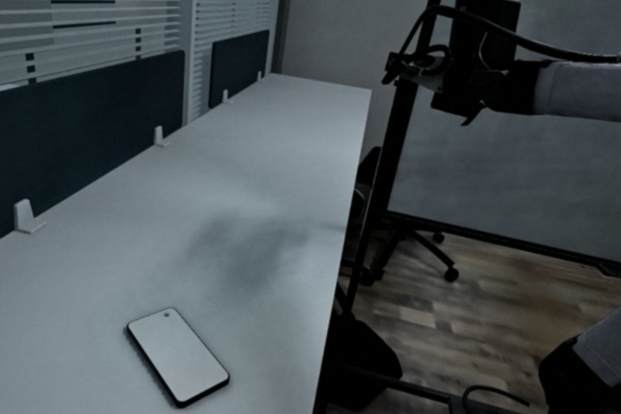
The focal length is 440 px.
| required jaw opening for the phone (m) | 0.08 |
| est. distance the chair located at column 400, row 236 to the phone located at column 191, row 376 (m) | 1.90 |
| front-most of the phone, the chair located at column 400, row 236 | phone |
